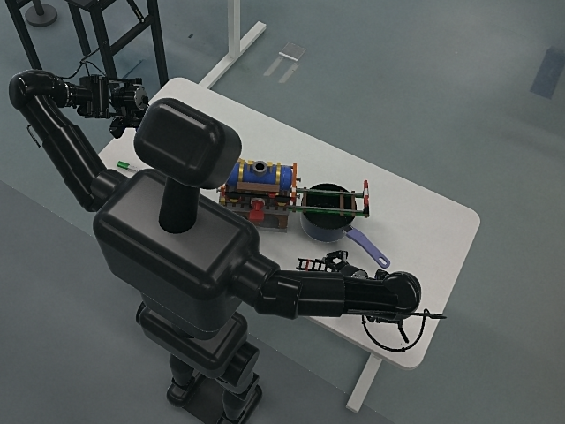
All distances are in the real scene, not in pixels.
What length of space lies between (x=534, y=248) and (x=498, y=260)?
199 millimetres

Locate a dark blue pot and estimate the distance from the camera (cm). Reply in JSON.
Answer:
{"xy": [316, 221], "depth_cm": 180.5}

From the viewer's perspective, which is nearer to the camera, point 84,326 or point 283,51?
point 84,326

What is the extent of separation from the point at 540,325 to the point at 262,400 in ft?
4.069

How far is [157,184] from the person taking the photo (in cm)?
118.8

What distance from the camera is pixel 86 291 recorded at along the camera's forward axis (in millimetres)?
2437

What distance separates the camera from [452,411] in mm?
2256

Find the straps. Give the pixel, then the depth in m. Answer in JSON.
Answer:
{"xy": [266, 189], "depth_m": 1.573}

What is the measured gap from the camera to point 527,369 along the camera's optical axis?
93.21 inches

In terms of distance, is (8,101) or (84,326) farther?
(8,101)

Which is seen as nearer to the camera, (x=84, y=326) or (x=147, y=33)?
(x=84, y=326)

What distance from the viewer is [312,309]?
111.9cm

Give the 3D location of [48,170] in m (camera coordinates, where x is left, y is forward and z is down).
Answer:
(1.128, 2.766, -0.198)

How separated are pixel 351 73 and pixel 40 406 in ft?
7.480

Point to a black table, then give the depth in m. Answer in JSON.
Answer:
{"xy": [154, 20], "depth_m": 2.644}

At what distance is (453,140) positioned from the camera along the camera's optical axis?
302.8cm

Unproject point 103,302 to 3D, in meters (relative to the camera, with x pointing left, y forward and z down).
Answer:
(0.751, 2.416, 0.380)

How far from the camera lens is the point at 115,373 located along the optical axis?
2258 millimetres

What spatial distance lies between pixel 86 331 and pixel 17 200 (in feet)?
2.491

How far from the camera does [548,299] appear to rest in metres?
2.549
